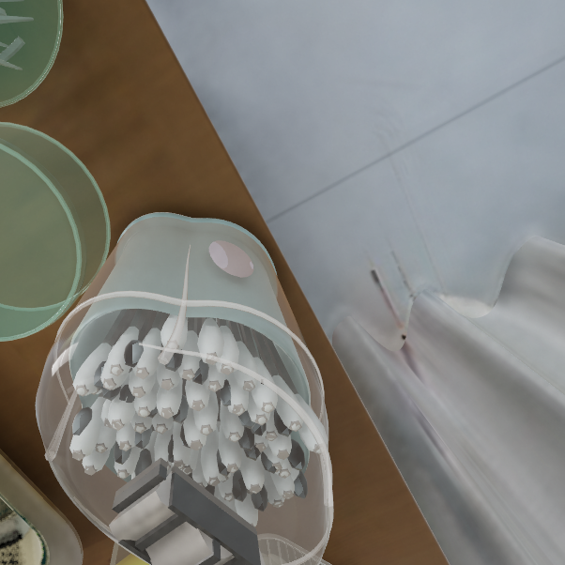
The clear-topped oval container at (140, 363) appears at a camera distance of 5.5 centimetres.
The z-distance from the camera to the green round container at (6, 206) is 9.3 centimetres.
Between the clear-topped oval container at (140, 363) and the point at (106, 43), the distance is 10.2 centimetres.
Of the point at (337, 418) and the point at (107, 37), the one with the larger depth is the point at (337, 418).
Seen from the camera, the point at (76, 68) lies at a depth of 11.0 centimetres.
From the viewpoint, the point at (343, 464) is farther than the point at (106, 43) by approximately 7.5 centimetres.
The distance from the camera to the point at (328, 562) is 20.7 centimetres.
